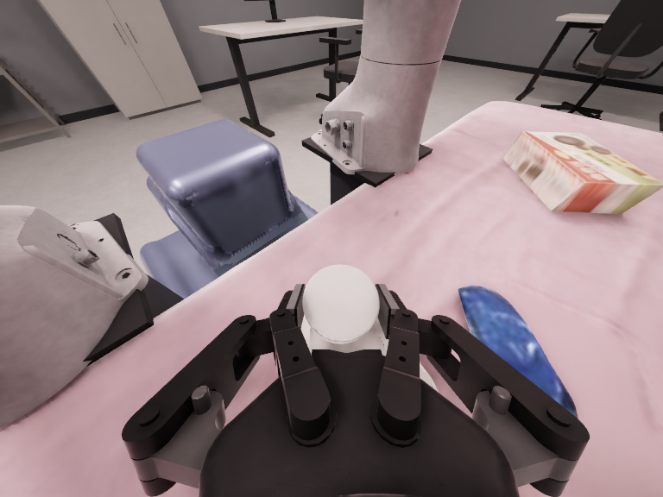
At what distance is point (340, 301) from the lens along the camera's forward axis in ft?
0.455

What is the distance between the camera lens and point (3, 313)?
13.1 cm

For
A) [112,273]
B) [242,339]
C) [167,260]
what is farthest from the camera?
[167,260]

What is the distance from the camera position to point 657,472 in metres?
0.133

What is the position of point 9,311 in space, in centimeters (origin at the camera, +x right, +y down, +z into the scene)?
(-21.9, 4.3, 13.3)

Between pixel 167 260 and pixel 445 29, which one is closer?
pixel 445 29

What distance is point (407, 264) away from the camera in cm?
23.5

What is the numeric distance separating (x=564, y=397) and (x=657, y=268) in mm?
240

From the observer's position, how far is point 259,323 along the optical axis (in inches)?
4.37

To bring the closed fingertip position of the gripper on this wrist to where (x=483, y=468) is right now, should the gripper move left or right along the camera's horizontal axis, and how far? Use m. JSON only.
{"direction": "right", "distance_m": 0.031}

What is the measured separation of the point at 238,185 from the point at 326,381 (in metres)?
0.355

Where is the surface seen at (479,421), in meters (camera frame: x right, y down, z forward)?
(0.053, 0.062, 0.070)

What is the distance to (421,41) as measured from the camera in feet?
0.733

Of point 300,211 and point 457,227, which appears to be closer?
point 457,227

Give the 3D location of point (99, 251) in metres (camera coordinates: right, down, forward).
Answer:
(-0.275, 0.004, 0.233)

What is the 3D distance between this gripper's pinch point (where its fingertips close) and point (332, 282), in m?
0.016

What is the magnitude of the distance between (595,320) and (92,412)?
1.488 feet

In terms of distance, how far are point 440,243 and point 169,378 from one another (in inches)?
12.37

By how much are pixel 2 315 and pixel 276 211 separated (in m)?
0.353

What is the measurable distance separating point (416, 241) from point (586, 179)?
0.235 m

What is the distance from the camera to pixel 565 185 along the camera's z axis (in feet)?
0.889

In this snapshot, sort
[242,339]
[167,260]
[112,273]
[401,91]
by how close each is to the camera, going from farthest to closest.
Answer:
[167,260], [401,91], [112,273], [242,339]

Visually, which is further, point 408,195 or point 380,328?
point 408,195

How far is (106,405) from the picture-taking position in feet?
0.511

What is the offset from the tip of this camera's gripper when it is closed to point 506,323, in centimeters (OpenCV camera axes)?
(14.8, 2.8, 2.0)

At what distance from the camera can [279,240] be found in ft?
0.848

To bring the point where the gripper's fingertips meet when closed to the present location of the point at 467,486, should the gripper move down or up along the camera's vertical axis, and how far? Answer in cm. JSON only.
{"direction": "down", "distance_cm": 1.8}
